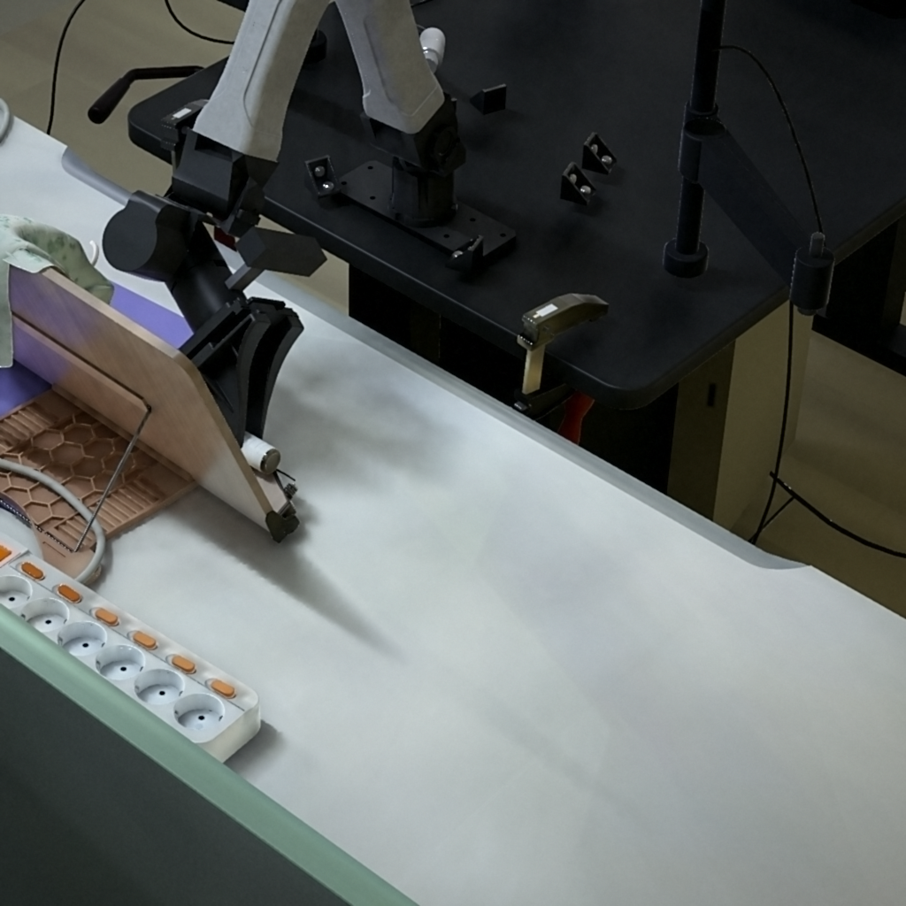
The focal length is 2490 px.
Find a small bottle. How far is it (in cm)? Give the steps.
Position in the image: (264, 455)
Edges: (243, 445), (278, 465)
Size in pixels = √((278 - 243)² + (465 - 445)²) = 40 px
Real size ≈ 3.5 cm
Distance from the camera = focal length × real size / size in pixels = 2490 × 3.5 / 40 = 217.9 cm
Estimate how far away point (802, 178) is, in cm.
261.3
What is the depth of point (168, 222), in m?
2.153
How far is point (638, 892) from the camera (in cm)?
186.9
